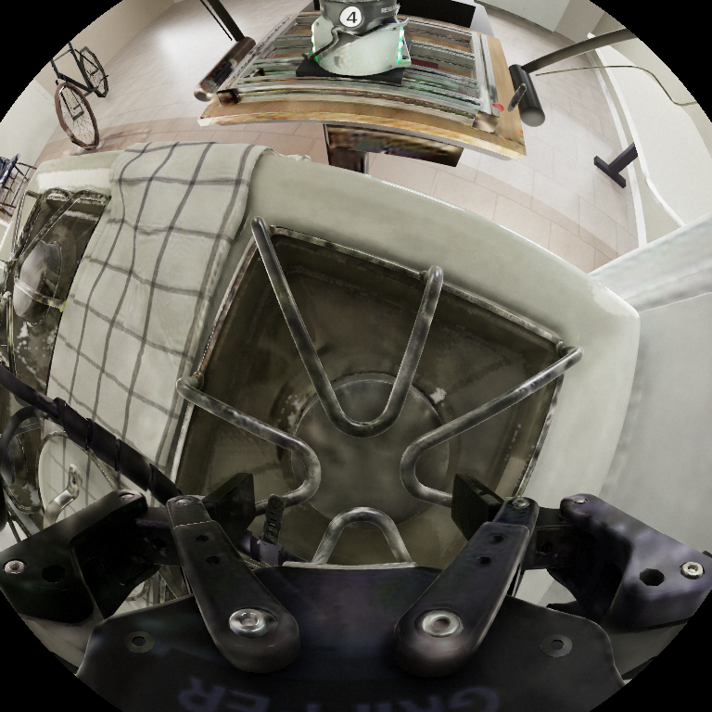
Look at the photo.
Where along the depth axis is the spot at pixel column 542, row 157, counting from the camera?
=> 113.2 centimetres.
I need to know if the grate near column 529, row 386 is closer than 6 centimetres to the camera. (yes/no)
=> No.
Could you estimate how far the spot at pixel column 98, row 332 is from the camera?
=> 16.1 centimetres.
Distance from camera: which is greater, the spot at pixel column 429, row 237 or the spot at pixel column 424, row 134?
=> The spot at pixel column 424, row 134.
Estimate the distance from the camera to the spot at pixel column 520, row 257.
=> 15.3 centimetres.
